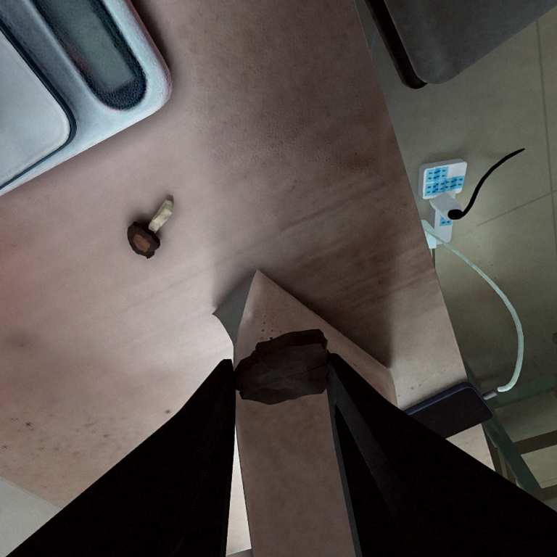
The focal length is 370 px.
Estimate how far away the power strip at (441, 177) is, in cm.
85.5
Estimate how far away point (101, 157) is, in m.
0.23
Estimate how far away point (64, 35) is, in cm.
18.1
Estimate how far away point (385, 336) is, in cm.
33.5
